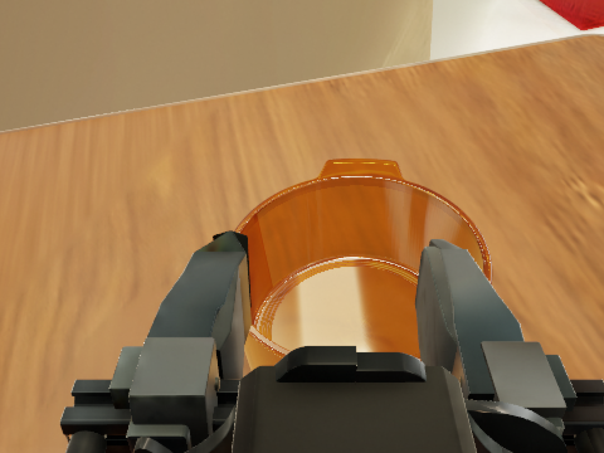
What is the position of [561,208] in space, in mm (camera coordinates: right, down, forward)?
(110, -8, 266)

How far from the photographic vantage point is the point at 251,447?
71 mm

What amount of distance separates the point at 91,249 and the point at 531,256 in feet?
0.59

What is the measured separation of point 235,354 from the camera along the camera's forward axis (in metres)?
0.13

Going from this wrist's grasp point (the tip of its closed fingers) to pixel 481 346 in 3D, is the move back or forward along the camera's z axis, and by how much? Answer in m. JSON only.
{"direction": "back", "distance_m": 0.038}

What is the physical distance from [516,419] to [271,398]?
0.04m

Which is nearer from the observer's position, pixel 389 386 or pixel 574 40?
pixel 389 386

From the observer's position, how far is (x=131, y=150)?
0.32 m

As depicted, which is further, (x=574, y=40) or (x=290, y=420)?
(x=574, y=40)

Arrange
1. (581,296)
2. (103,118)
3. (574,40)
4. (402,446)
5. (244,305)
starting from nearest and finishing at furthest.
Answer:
(402,446) → (244,305) → (581,296) → (103,118) → (574,40)

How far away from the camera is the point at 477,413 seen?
9.4 centimetres

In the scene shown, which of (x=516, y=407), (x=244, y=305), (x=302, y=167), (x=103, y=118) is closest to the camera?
(x=516, y=407)

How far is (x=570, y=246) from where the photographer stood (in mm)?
250

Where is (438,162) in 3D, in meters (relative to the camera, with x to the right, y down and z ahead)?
(0.064, -0.030, 0.293)

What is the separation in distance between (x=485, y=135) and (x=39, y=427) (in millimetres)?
229

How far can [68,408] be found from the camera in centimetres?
11.3

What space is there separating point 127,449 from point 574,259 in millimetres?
191

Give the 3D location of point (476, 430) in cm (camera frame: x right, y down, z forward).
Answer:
(2.3, 2.8, 8.5)

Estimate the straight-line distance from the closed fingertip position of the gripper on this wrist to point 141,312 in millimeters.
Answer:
114

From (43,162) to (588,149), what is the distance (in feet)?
0.86

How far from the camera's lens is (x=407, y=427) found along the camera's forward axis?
72mm

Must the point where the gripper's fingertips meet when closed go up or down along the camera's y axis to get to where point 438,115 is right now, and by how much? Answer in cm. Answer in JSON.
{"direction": "up", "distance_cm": 6.7}

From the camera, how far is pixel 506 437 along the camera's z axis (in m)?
0.10

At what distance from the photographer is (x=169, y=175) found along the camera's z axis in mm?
300

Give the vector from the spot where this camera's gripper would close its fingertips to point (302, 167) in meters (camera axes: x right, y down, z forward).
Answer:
(-0.007, -0.038, 0.146)

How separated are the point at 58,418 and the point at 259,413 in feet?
0.53

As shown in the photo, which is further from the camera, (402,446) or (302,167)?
(302,167)
